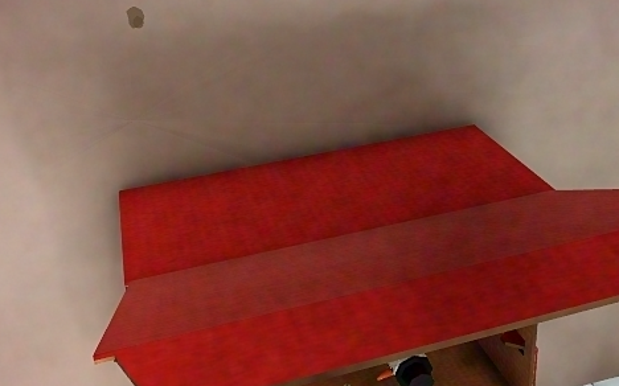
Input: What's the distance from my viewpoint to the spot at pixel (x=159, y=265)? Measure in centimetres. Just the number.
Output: 35.0
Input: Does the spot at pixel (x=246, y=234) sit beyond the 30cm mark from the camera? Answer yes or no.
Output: Yes
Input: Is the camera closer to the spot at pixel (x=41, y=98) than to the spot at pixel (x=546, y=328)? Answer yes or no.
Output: Yes
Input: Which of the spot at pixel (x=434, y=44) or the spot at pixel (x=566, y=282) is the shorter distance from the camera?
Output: spot at pixel (x=566, y=282)
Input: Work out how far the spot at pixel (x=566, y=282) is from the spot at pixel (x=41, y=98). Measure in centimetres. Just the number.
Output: 30.3
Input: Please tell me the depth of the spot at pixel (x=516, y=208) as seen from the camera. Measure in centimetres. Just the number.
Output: 32.6
